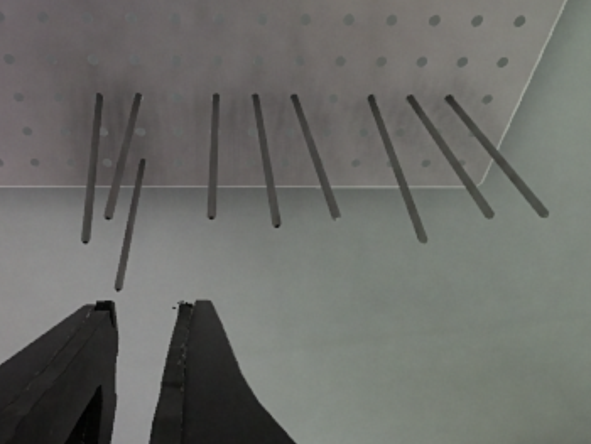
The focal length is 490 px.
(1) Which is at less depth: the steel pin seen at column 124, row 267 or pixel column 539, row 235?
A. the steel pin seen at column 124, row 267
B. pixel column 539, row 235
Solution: A
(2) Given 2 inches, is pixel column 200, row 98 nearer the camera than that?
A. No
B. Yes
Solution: A
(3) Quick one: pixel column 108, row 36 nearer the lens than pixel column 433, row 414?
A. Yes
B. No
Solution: A
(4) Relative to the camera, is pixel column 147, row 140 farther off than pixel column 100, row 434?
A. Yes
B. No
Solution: A
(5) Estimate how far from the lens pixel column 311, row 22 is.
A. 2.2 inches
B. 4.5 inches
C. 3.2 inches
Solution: B
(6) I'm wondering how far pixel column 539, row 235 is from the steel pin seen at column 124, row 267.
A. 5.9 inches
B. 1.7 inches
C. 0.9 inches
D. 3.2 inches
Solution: A
